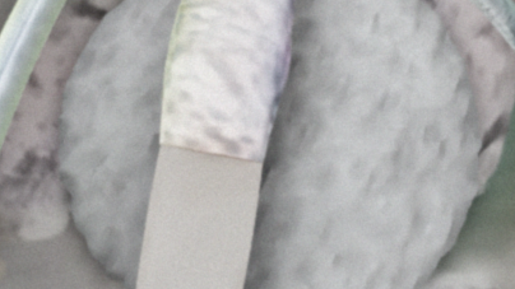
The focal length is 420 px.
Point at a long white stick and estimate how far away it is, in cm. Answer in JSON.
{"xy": [5, 75], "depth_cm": 5.3}
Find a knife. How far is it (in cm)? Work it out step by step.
Location: (207, 70)
Opposite edges: (160, 126), (267, 143)
Apparent size = sqrt((267 - 160)^2 + (143 - 126)^2) = 108 px
Physical size: about 1.8 cm
Depth = focal length * physical size / apparent size = 420 * 1.8 / 108 = 7.0 cm
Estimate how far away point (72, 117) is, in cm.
9.2
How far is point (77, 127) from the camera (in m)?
0.09
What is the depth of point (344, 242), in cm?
7.9
